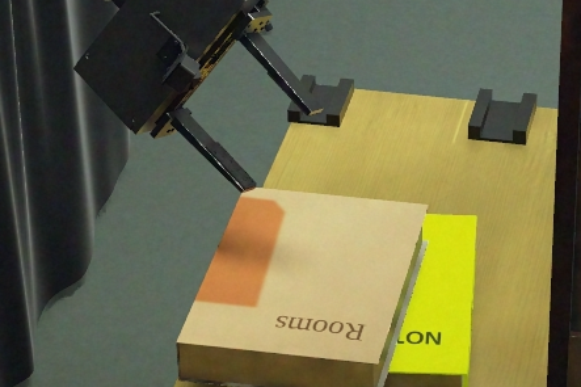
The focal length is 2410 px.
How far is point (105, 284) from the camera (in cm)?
348.8
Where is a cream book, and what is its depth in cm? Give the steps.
Pixel: (290, 286)
Endpoints: (203, 281), (409, 304)
Size in the image = sqrt((409 - 203)^2 + (304 - 281)^2) = 207 px
True size ≈ 18.2 cm
Distance = focal length * true size / size in the image = 2410 * 18.2 / 207 = 211.9 cm
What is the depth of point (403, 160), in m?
2.380
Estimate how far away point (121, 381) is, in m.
3.300
